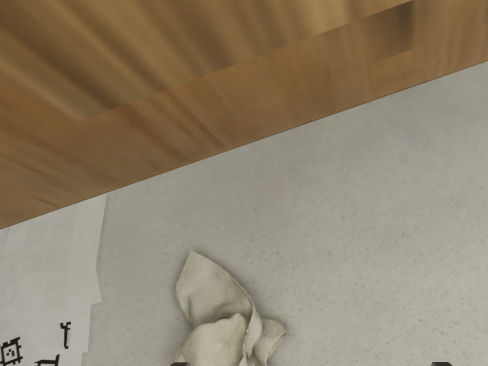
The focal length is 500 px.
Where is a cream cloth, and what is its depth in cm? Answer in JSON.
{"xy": [217, 364], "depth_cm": 63.3}
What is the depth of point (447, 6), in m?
0.172
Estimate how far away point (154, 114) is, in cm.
18.4
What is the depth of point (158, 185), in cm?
79.5
